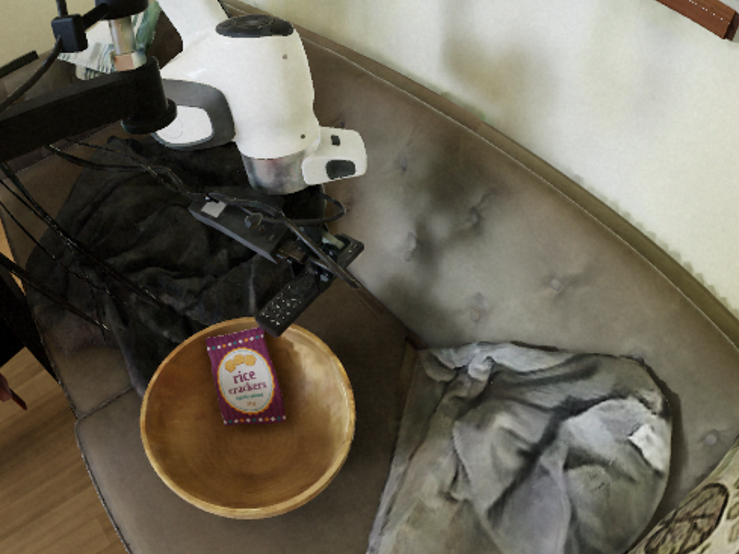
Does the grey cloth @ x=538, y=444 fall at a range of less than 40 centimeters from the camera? No.
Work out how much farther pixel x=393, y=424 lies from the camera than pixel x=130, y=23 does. 51.2 centimeters, approximately.
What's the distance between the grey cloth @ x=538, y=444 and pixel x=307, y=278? Somewhere around 38.4 centimeters.
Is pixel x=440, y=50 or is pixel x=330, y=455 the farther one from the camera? Pixel x=440, y=50, by depth.
